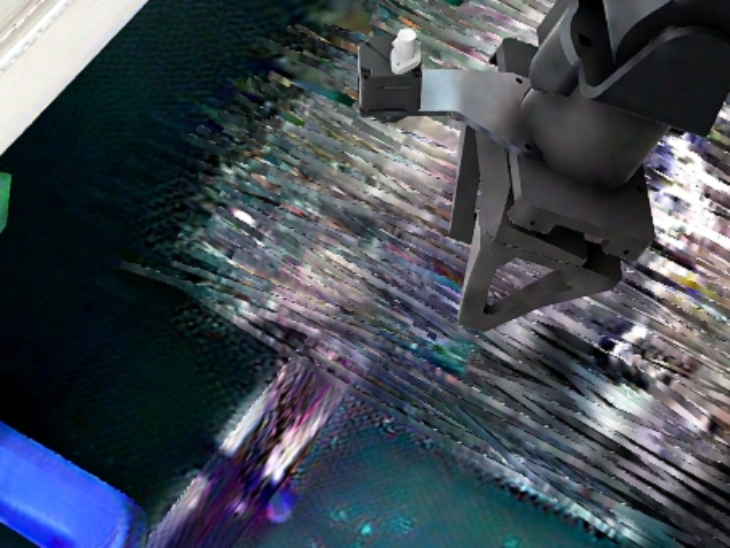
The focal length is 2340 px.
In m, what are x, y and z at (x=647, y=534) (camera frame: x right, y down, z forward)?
(0.148, 0.137, 1.223)

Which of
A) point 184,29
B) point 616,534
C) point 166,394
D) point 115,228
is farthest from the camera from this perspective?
point 184,29

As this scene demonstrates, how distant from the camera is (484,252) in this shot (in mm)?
983

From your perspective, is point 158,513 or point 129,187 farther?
point 129,187

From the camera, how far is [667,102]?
937 millimetres

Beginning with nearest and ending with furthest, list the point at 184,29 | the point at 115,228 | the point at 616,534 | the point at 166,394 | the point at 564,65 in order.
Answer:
the point at 564,65 → the point at 616,534 → the point at 166,394 → the point at 115,228 → the point at 184,29

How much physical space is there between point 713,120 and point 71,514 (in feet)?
1.486

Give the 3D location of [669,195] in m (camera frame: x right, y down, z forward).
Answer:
(0.169, -0.043, 1.297)

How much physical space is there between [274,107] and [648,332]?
1.096 ft

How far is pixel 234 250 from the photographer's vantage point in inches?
53.40

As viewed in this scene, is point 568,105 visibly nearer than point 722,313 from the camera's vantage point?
Yes

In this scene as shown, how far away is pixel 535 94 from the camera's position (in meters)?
0.984

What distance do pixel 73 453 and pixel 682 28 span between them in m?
0.511

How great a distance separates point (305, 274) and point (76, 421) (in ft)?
0.496

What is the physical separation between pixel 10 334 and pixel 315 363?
18.3 cm

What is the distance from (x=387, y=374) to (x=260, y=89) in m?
0.206

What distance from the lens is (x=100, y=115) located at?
1.466m

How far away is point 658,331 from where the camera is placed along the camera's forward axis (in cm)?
124.4

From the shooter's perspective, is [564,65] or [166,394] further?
[166,394]

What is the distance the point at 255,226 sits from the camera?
1.398m

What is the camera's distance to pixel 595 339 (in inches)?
48.78

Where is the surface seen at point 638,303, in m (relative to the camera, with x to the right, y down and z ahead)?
(0.147, 0.016, 1.253)

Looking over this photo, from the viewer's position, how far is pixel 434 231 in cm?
129.8
